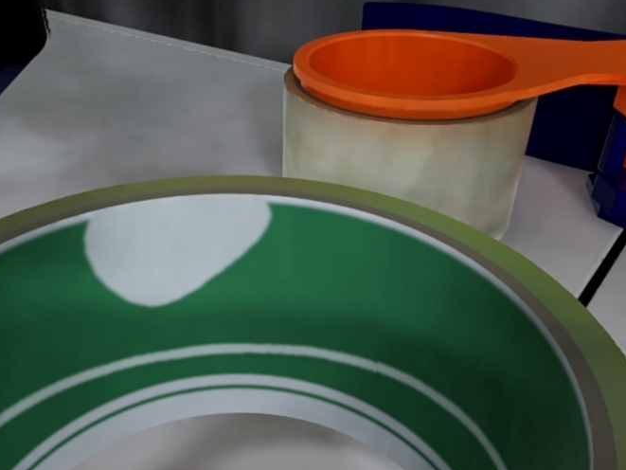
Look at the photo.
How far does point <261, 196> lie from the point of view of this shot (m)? 0.102
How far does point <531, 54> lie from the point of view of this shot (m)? 0.252
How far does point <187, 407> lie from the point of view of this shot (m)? 0.123
